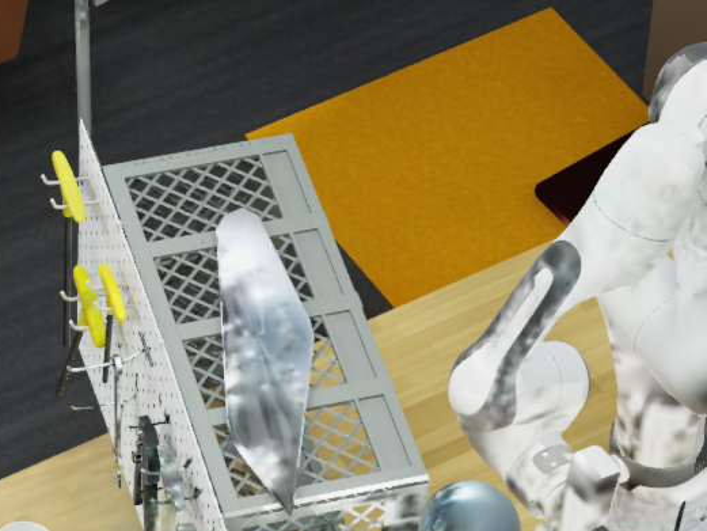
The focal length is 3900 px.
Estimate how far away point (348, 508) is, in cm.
446.8
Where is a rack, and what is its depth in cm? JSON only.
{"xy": [166, 367], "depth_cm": 459.2}
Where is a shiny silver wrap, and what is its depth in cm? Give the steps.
Pixel: (274, 332)
Opposite edges: (223, 364), (312, 360)
Apparent size = √((312 - 223)² + (364 - 360)²) = 89 px
Real size ≈ 10.4 cm
Depth = focal length · real size / apparent size = 3900 · 10.4 / 89 = 455.7 cm
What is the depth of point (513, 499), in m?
4.973
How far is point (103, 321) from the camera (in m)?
4.934
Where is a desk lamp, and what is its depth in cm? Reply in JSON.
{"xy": [470, 523], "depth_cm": 431.6}
